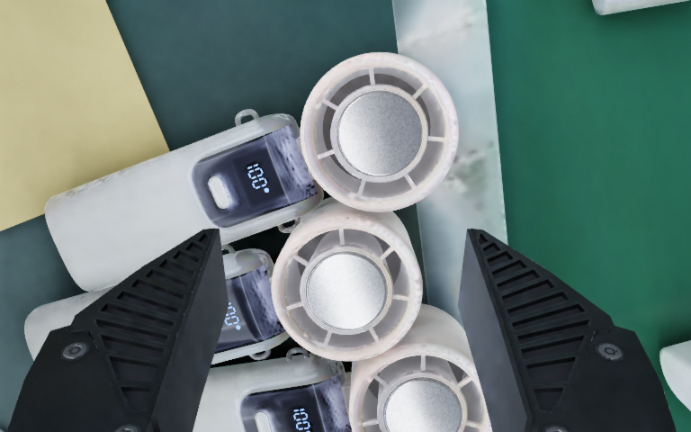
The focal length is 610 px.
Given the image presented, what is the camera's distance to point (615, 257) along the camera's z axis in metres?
0.284

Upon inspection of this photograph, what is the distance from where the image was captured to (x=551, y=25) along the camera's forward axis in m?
0.265

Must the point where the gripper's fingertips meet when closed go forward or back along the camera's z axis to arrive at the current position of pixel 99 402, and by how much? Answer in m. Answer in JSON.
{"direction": "back", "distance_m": 0.065}

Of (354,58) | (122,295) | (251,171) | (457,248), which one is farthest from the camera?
(457,248)

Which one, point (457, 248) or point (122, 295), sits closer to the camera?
point (122, 295)

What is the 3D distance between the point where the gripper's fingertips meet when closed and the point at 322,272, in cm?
3.7

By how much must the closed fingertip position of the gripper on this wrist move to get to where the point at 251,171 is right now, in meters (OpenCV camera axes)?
(-0.034, -0.028, 0.046)

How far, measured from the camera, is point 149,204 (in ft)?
0.772

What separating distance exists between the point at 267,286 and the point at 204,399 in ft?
0.187

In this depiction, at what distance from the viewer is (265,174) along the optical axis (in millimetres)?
226

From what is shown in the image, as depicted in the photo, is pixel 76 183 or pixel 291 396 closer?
pixel 291 396

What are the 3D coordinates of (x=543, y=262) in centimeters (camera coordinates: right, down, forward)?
(9.3, 2.2, 28.4)

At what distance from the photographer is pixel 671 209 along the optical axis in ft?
0.918

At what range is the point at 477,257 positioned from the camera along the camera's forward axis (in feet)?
0.511

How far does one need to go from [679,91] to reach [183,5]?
0.721 feet

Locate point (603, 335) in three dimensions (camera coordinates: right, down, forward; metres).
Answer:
(0.056, 0.026, 0.132)

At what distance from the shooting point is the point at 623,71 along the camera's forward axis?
26.9cm

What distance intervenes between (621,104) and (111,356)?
239mm

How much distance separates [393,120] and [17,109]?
6.53 inches

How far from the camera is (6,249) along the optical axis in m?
0.272

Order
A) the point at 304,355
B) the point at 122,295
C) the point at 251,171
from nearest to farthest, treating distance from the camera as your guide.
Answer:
1. the point at 122,295
2. the point at 251,171
3. the point at 304,355

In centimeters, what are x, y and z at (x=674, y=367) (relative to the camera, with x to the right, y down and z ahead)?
(14.8, 6.8, 27.4)

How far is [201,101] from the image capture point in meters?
0.261

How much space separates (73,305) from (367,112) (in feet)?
0.483

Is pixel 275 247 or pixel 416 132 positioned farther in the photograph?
pixel 275 247

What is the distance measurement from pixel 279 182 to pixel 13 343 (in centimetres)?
15.7

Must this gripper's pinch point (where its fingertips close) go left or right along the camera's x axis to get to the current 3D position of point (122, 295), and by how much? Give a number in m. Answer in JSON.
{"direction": "left", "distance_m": 0.052}
